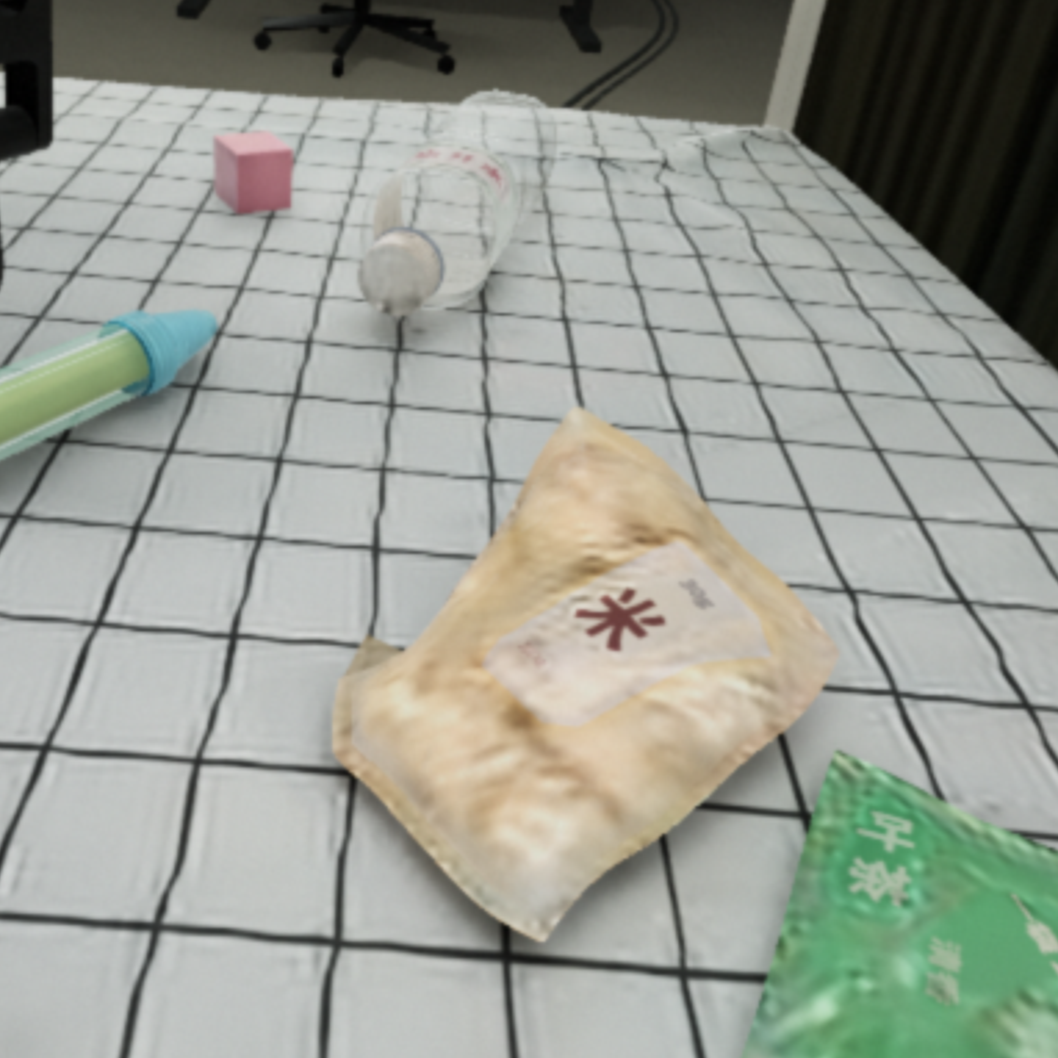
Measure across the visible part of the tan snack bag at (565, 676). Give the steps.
True span ≈ 8.2 cm
Edge pixels: (465, 574), (693, 808)
Span in the image = sqrt((693 - 465)^2 + (808 - 574)^2) = 327 px
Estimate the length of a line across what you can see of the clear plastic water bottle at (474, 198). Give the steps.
True span ≈ 6.2 cm
Edge pixels: (410, 157), (516, 226)
Span in the image = sqrt((516 - 410)^2 + (226 - 157)^2) = 126 px
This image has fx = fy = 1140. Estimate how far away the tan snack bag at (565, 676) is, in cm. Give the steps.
Depth = focal length * true span / span in the image = 1140 * 8.2 / 327 = 28.6 cm
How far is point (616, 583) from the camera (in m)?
0.296
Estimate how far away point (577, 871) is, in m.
0.247
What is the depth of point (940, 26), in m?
1.015
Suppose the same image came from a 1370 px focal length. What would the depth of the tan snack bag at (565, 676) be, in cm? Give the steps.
Depth = focal length * true span / span in the image = 1370 * 8.2 / 327 = 34.4 cm
